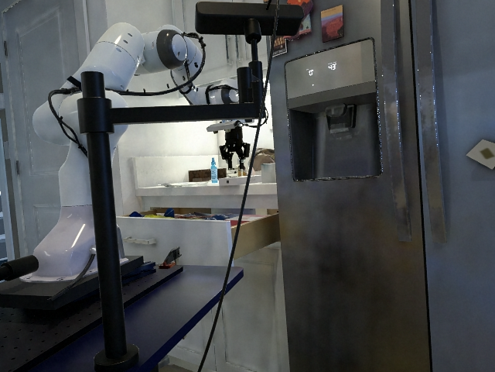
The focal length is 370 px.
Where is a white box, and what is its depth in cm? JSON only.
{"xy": [223, 182], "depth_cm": 146.6}
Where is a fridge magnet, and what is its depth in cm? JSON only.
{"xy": [484, 152], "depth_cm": 85.5}
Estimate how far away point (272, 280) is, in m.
1.407
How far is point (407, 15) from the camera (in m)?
0.959
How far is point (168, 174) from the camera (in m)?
1.965
